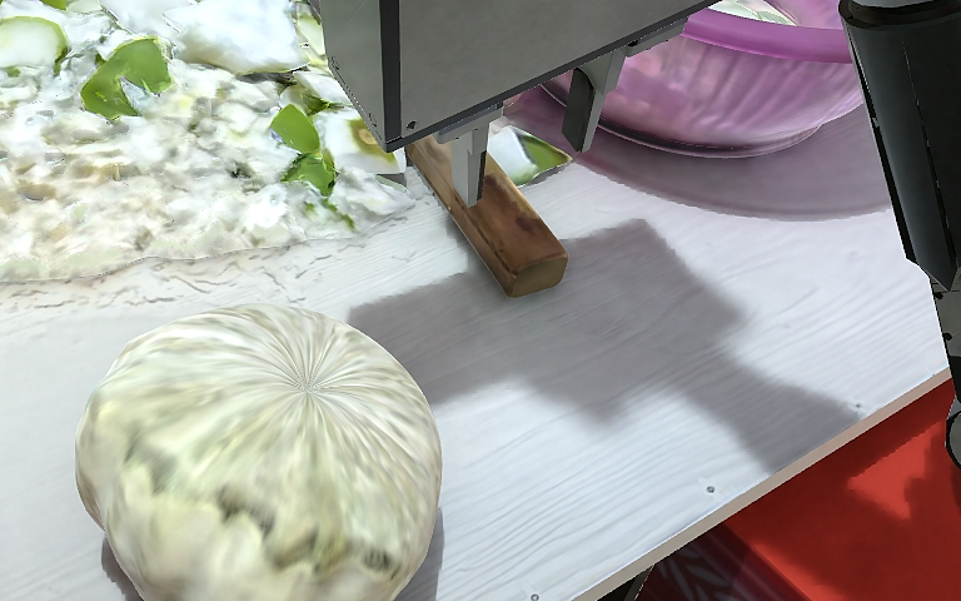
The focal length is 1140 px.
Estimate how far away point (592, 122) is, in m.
0.48
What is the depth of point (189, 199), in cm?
50.8
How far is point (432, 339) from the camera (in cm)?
50.6
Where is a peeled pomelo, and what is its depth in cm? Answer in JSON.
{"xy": [323, 432], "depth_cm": 35.6}
